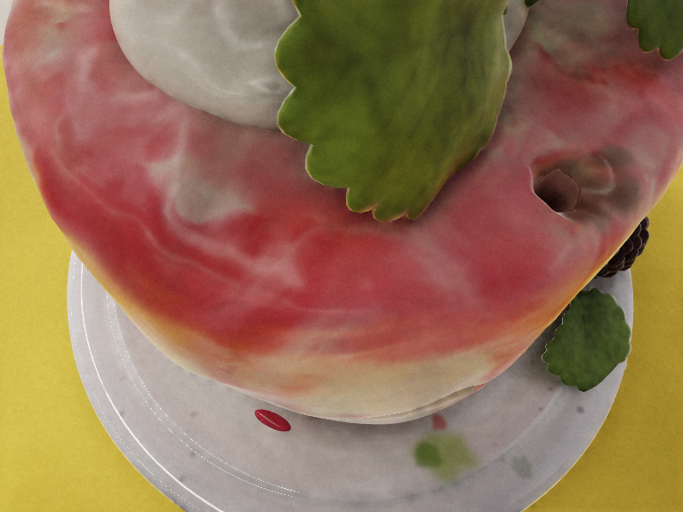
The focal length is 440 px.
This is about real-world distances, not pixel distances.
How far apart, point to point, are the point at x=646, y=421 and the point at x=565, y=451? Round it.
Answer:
6 cm
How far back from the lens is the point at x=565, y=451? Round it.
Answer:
8 cm
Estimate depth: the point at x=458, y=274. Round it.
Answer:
4 cm
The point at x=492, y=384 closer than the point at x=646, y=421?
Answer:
Yes
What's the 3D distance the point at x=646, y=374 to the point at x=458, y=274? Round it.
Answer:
13 cm
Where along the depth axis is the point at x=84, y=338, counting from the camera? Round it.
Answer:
9 cm
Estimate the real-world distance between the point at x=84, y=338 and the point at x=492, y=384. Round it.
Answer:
8 cm
